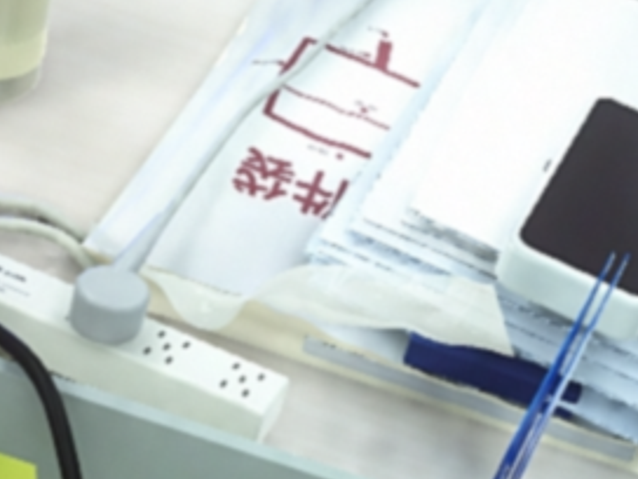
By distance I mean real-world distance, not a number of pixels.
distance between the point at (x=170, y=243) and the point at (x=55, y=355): 10.4 cm
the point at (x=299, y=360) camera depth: 92.1 cm
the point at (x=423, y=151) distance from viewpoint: 95.1 cm
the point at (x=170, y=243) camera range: 91.5 cm
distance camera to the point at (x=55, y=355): 84.3 cm
